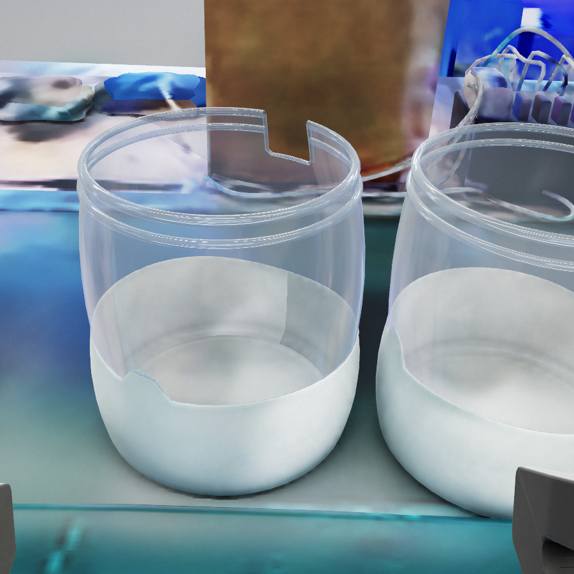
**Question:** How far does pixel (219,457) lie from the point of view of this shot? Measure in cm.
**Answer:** Approximately 39.4 cm

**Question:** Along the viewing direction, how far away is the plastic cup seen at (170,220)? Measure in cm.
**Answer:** Approximately 32.1 cm

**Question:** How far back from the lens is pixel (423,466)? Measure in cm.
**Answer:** Approximately 41.7 cm

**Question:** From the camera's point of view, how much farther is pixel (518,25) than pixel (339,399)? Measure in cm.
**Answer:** Approximately 116.8 cm

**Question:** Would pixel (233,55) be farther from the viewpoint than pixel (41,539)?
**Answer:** Yes

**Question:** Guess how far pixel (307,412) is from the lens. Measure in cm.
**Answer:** Approximately 39.7 cm

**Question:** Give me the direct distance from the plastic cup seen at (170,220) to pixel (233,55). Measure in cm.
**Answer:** Approximately 43.1 cm

